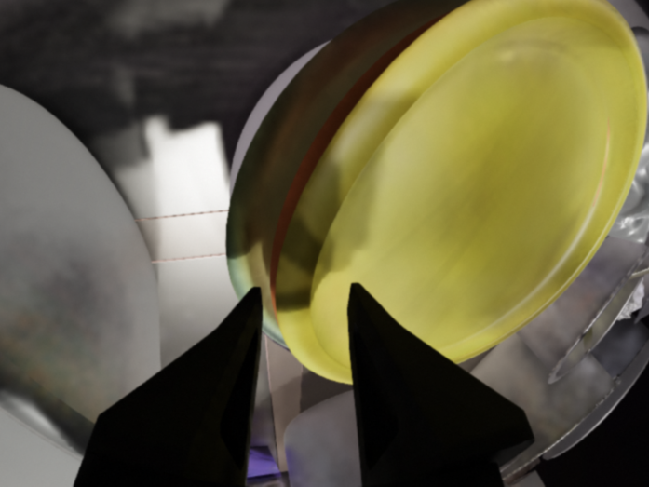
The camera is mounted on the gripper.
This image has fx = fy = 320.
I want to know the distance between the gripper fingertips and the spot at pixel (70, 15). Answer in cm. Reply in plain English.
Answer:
My estimate: 22.0 cm.
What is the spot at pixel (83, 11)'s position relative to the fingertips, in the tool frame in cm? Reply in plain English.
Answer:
Go 14.0 cm to the left, 12.5 cm up and 10.3 cm forward.
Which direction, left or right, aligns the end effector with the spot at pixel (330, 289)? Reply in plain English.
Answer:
I'd say right.
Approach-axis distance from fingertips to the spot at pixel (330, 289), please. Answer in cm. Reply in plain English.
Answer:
Around 1.8 cm forward.
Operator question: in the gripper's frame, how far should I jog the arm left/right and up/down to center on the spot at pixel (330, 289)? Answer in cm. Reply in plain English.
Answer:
The sideways and vertical offset from the gripper's axis to the spot at pixel (330, 289) is 1.1 cm to the right and 1.2 cm down.
